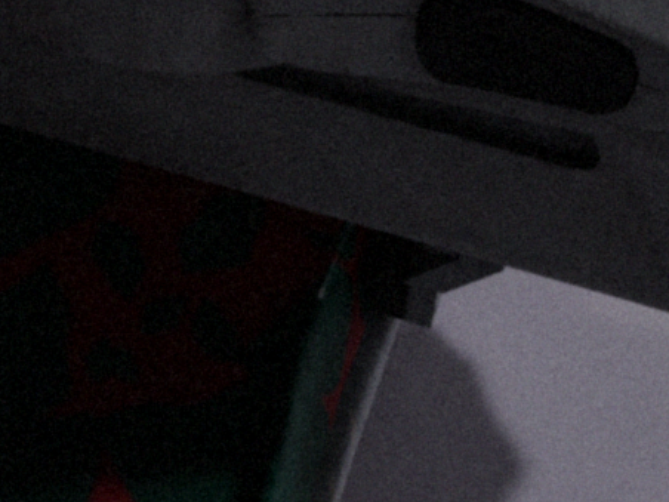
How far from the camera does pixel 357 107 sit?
1.499ft

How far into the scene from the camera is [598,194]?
45.7cm

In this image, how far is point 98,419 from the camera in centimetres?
49.9

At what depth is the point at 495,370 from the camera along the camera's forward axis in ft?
2.026

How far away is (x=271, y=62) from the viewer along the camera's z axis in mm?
416

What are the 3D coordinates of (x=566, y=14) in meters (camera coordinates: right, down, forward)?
(0.031, -0.032, 0.393)

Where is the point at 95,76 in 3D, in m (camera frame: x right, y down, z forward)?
(-0.039, -0.028, 0.471)

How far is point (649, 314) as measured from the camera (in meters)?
0.626

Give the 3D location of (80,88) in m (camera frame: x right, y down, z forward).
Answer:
(-0.042, -0.027, 0.475)

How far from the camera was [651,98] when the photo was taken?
1.330ft

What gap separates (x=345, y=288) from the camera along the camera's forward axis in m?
0.518

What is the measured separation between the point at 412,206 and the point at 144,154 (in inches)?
1.85

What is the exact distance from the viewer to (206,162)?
483 millimetres
